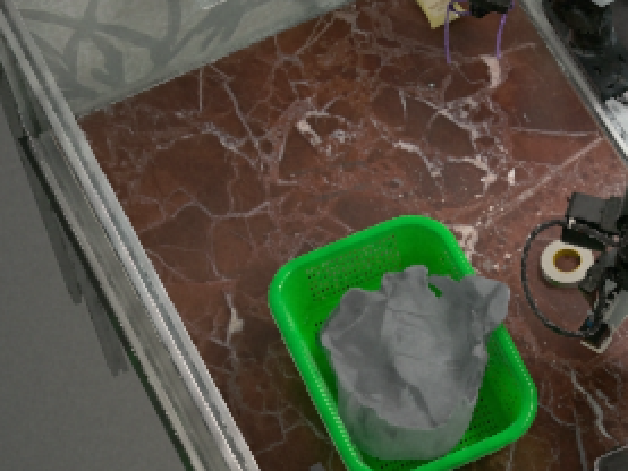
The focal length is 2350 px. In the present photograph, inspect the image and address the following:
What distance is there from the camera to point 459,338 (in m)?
3.132

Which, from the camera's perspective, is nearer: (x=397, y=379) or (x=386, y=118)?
(x=397, y=379)

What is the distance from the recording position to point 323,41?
11.470 ft

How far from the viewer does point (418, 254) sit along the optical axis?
323.0 cm

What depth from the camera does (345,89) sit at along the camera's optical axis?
3445mm

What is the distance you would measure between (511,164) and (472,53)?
208 millimetres

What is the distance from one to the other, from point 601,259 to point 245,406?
0.520m

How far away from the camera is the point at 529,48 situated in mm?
3453

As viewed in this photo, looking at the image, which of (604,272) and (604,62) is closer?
(604,272)

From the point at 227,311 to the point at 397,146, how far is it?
357 millimetres

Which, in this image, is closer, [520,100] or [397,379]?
[397,379]

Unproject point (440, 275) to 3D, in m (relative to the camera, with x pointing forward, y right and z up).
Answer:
(3.212, 0.174, -0.054)

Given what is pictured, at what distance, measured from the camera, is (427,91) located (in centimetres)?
342.8

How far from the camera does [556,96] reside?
3402 millimetres

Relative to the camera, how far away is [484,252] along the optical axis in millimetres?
3269

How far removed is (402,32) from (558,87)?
25.4 cm

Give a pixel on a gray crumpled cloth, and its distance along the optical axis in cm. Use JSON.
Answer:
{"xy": [402, 343], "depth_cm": 314.9}

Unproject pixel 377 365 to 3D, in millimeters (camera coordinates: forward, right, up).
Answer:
(3140, 85, -175)
